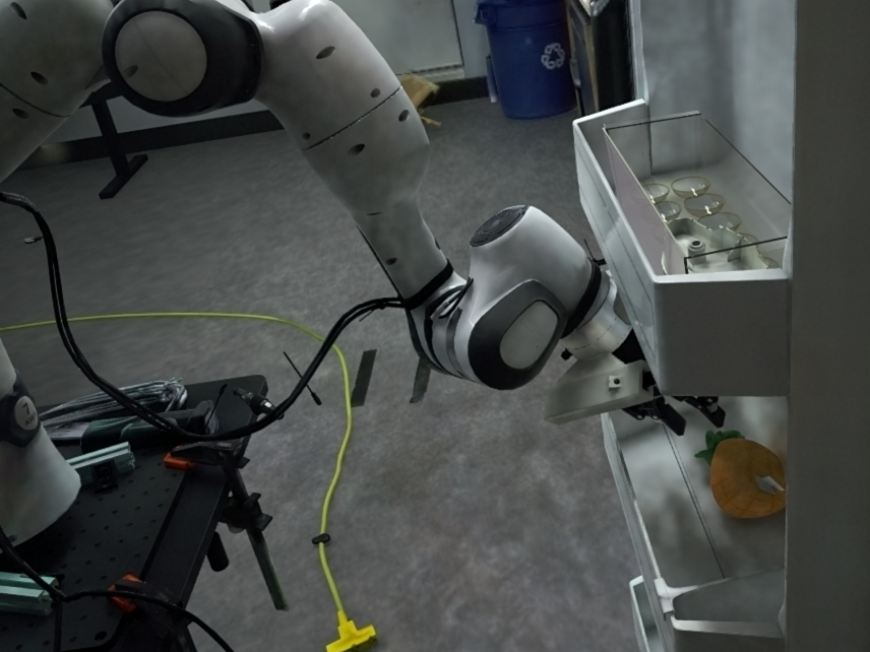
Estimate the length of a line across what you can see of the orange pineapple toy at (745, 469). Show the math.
Physical size: about 7.7 cm
Opposite edges: (711, 486), (776, 455)
Size in the image = sqrt((776 - 711)^2 + (486 - 455)^2) = 72 px
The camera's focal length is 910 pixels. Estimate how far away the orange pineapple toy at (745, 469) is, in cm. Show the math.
Depth = focal length * physical size / size in the image = 910 * 7.7 / 72 = 97.3 cm
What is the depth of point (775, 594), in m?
0.809
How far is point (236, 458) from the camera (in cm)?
102.4
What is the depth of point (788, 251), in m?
0.591
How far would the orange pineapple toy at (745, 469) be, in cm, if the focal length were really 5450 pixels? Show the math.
Depth = focal length * physical size / size in the image = 5450 * 7.7 / 72 = 582.8 cm
